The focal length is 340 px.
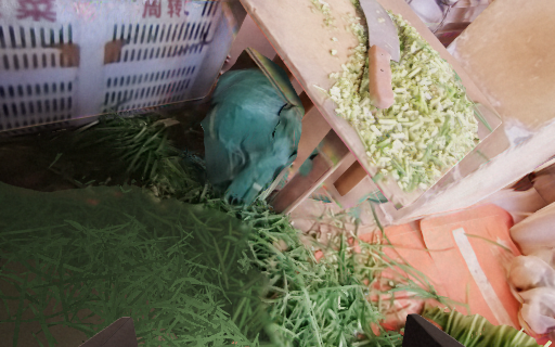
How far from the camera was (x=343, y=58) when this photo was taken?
0.496 metres

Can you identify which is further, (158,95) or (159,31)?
(158,95)

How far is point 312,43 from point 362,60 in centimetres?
8.2

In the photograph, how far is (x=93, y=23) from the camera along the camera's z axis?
48.5 centimetres

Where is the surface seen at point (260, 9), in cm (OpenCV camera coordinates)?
(-2.2, -22.0, 45.9)

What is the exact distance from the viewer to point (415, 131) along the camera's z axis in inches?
17.92

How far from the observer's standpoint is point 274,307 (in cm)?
60.3

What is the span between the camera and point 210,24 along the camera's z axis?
61.5 cm

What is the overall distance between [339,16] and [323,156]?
22.6cm

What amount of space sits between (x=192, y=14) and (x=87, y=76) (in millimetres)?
199

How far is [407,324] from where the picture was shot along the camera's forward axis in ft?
0.333

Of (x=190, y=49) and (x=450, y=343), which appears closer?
(x=450, y=343)

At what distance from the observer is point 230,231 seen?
667mm

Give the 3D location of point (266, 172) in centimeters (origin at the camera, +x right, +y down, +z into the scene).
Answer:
(-2.0, -0.1, 61.0)

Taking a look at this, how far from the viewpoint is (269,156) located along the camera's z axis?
1.947ft

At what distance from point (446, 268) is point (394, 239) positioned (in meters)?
0.176

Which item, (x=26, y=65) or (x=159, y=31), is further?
(x=159, y=31)
